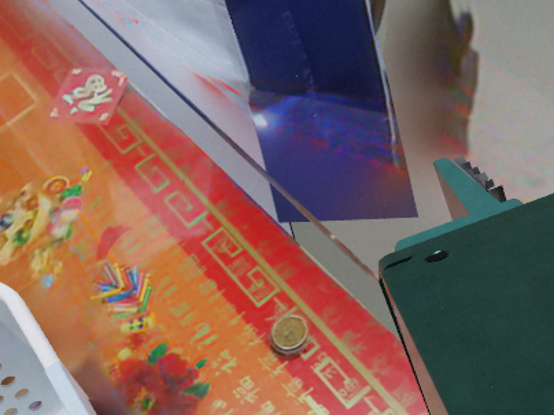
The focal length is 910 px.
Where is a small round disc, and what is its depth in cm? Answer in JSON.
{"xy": [298, 332], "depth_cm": 52.5}
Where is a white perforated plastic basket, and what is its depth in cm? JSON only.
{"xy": [21, 358], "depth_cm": 48.0}
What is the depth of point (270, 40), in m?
0.750
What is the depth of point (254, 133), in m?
0.824
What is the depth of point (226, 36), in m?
0.726
